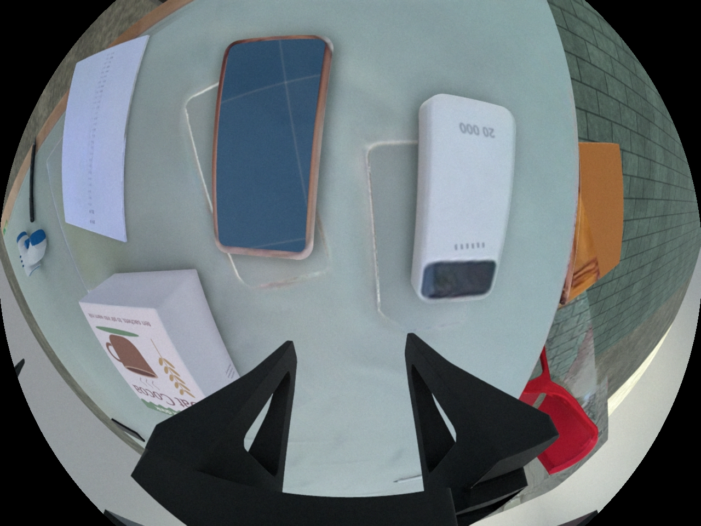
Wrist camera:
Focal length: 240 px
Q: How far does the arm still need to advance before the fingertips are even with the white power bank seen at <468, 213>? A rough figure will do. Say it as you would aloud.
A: seven centimetres
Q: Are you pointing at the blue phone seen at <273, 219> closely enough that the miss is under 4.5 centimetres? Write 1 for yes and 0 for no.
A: 0
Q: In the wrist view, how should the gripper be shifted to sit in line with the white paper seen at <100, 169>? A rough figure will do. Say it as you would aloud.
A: twenty-six centimetres to the left, eleven centimetres up
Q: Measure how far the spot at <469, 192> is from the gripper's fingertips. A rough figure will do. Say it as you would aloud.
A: twelve centimetres
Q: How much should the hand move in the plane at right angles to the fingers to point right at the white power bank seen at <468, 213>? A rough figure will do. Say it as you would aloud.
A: eight centimetres to the right, five centimetres up
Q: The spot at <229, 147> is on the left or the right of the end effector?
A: left
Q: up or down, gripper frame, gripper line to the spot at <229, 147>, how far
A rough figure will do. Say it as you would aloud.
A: ten centimetres up
